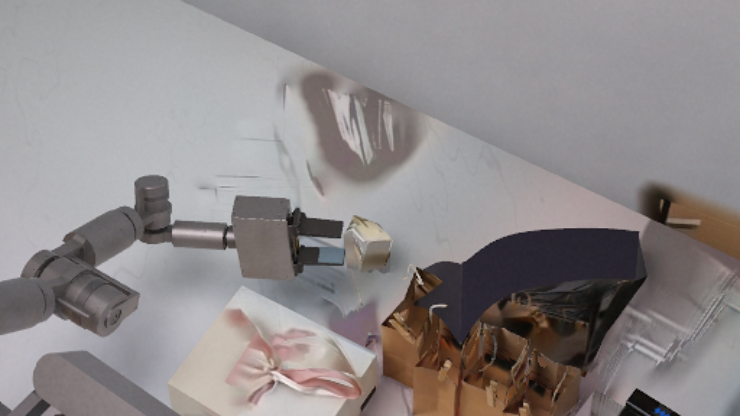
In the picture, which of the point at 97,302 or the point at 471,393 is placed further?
the point at 471,393

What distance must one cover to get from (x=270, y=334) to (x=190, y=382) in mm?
150

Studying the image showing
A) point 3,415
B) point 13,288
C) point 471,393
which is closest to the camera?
point 3,415

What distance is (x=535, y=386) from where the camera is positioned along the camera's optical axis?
1905 millimetres

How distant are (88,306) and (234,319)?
0.40 meters

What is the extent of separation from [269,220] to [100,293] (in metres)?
0.29

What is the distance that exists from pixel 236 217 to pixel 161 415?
788 millimetres

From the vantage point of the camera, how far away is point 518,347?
6.152 feet

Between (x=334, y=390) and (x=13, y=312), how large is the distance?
0.57 metres

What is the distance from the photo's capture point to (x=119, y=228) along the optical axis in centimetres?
175.4

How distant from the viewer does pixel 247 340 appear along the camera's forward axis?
1.95 meters

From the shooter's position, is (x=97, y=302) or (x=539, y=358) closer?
(x=97, y=302)

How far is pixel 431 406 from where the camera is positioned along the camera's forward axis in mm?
1906

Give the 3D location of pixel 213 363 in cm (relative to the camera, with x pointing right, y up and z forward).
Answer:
(-24.8, -24.6, 192.0)

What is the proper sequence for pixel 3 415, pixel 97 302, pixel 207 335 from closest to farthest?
pixel 3 415 < pixel 97 302 < pixel 207 335

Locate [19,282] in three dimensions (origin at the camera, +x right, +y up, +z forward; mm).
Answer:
(-439, -93, 1518)

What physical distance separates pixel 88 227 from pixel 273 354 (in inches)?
14.05

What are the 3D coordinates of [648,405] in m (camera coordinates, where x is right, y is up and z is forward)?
(0.403, -0.286, 1.758)

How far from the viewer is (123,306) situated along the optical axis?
163.0 centimetres

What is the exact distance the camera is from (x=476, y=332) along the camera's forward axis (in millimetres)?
1870

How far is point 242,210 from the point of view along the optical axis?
70.91 inches

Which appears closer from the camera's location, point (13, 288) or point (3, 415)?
point (3, 415)

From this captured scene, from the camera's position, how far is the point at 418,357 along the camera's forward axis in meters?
1.90
